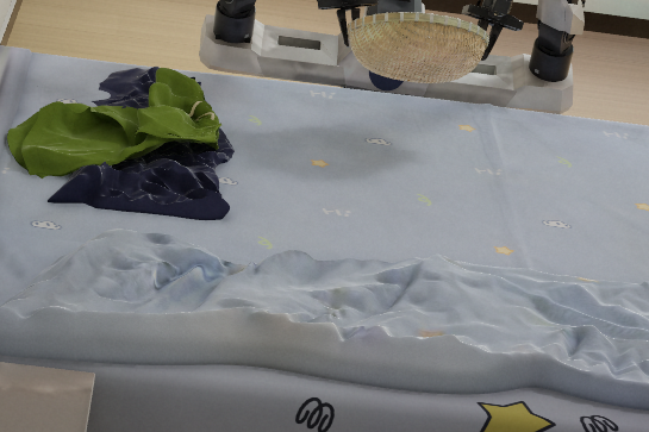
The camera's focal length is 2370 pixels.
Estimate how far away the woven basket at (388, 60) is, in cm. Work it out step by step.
True size ≈ 25.5 cm
Edge pixels: (351, 47), (487, 47)
Size in pixels = 487 - 351 = 136 px
Distance from the camera = focal length · true size / size in pixels = 2370 · 25.5 / 136 = 444.4 cm
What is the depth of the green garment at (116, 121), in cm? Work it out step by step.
True size ≈ 39.8 cm
Edge pixels: (7, 140), (210, 105)
Size in pixels = √((210 - 7)² + (140 - 105)²) = 206 px
Distance from the camera = focal length · true size / size in pixels = 2370 · 39.8 / 206 = 457.9 cm
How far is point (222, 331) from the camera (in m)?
3.60
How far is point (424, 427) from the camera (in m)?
3.54
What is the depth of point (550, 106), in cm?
493.7
